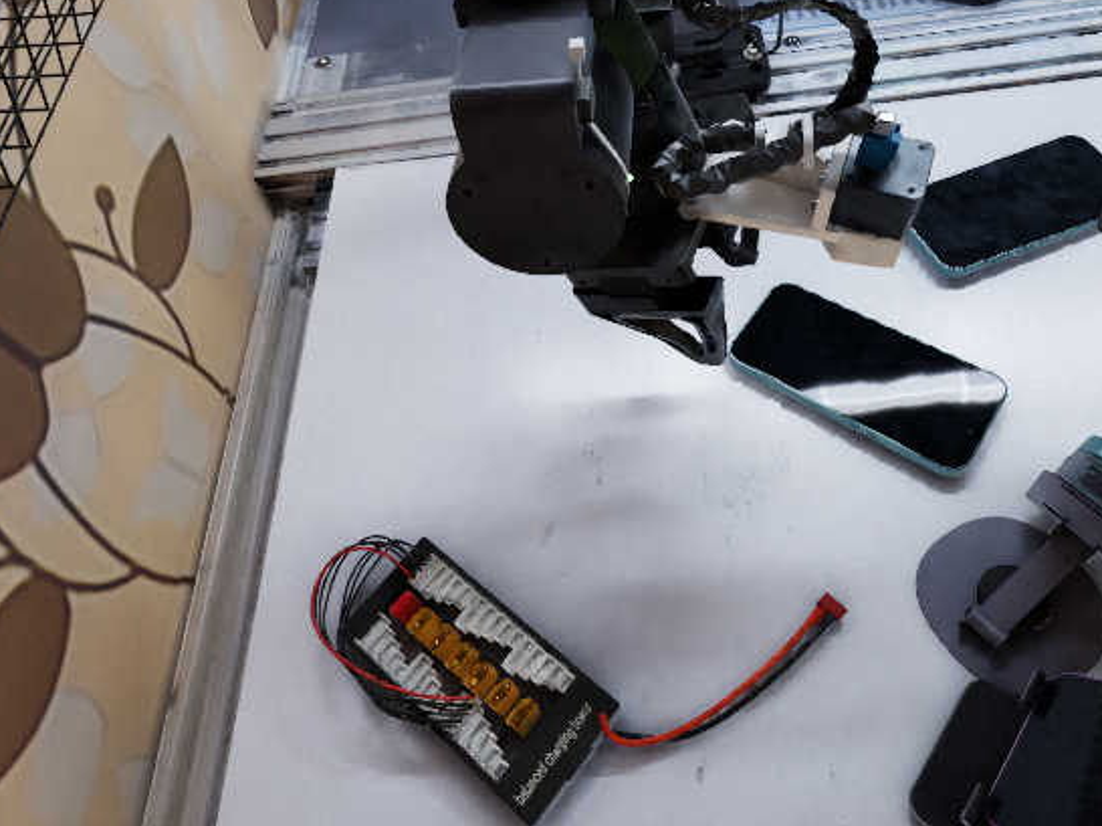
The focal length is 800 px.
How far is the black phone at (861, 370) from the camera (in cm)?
44.1
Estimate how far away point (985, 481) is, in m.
0.432
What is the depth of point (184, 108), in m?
0.565
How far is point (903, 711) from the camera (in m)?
0.379
